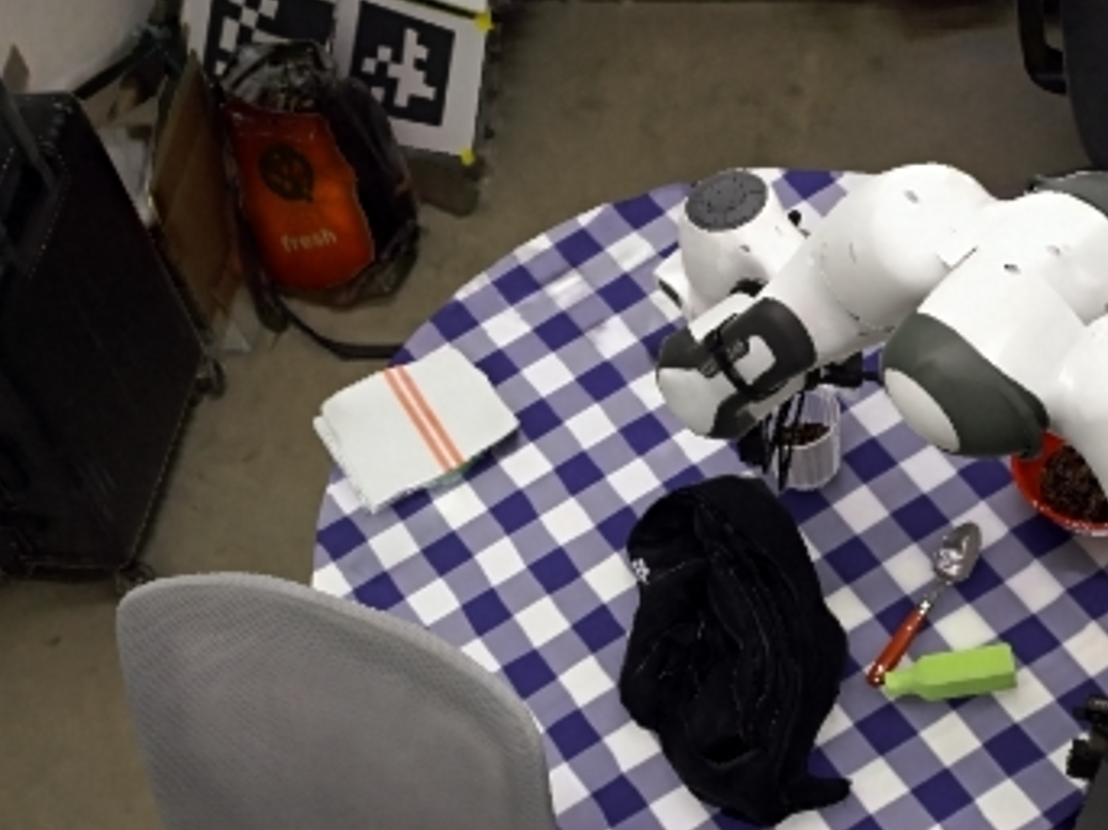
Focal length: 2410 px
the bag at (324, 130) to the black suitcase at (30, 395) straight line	2 feet
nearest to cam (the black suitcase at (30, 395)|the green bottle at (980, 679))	The green bottle
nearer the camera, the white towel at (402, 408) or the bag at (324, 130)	The white towel
